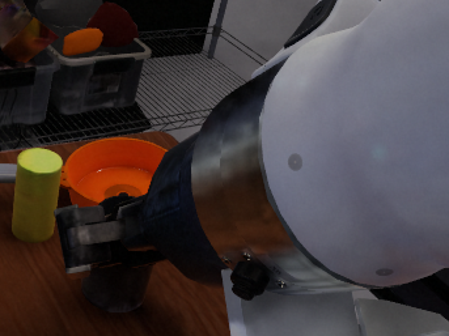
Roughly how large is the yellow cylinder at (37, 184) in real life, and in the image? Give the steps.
Actual span ≈ 6.6 cm
Edges: (32, 243), (41, 149)
Apparent span = sqrt((41 - 32)^2 + (243 - 149)^2) = 94 px
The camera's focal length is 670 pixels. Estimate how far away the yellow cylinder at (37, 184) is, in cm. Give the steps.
Distance = focal length * actual span / apparent span = 670 * 6.6 / 94 = 47.0 cm
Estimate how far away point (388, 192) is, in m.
0.17
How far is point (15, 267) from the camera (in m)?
0.45
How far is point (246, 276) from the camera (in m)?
0.23
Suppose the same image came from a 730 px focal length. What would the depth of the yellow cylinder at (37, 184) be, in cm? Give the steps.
Distance = focal length * actual span / apparent span = 730 * 6.6 / 94 = 51.3 cm
